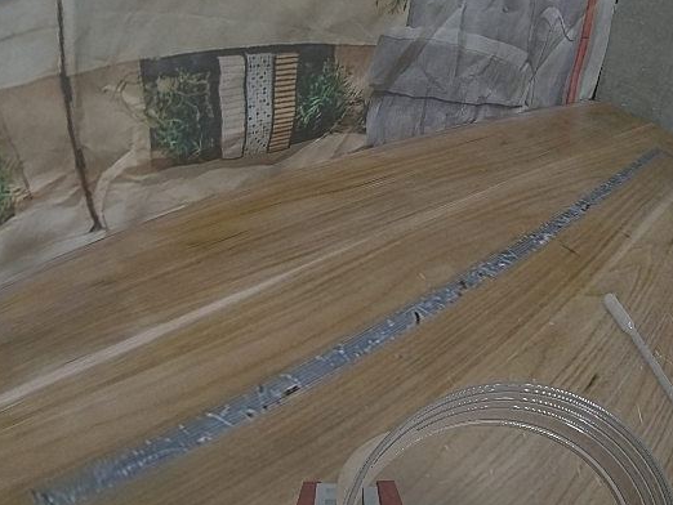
Which is farther away in this picture, the surface at (446, 117) or the translucent pipette at (619, 312)?
[A] the translucent pipette at (619, 312)
[B] the surface at (446, 117)
Answer: [B]
The surface at (209, 188) — depth?
[A] 264 millimetres
[B] 151 millimetres
[C] 86 millimetres
[D] 462 millimetres
Answer: [D]
What's the range from the camera to the surface at (293, 57)?
[A] 405 millimetres
[B] 243 millimetres
[C] 674 millimetres
Answer: [A]
